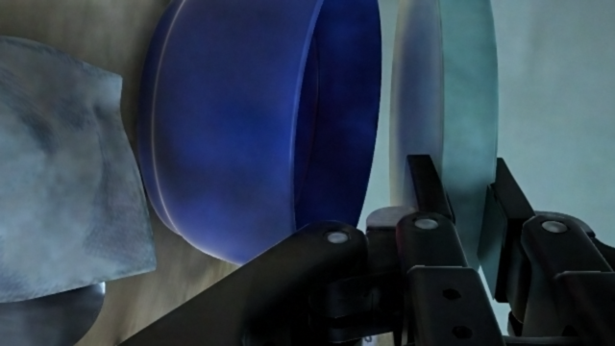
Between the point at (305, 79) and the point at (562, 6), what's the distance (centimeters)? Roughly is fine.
24 cm
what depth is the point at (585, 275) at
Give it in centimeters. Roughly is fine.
10 cm
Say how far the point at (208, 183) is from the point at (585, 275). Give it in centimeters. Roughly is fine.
10 cm
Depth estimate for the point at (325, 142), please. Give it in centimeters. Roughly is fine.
26 cm
